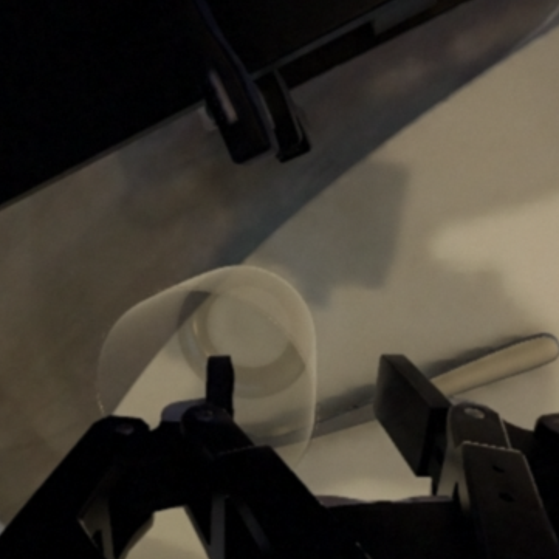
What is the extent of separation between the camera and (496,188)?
0.660 feet

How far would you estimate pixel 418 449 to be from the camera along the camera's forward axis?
139 millimetres

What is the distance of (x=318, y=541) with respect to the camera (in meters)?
0.074

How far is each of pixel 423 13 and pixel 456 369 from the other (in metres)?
0.699

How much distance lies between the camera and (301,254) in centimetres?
21.8

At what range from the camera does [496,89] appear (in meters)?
0.194

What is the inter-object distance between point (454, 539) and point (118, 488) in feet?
0.232

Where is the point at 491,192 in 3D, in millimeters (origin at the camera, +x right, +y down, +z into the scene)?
(73, -28, 202)

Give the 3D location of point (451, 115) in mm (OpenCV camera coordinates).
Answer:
(57, -53, 198)

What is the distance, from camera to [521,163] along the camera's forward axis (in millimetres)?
198

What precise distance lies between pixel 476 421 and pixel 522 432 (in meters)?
0.016

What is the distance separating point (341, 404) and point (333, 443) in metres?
0.021

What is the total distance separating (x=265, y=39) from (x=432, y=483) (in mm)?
169

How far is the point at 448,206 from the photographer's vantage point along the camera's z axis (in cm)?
20.5

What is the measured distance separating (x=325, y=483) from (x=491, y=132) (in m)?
0.161

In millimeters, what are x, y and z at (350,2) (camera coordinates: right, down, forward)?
(23, -95, 206)

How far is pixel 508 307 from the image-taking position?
0.210 metres

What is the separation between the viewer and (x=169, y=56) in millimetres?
220
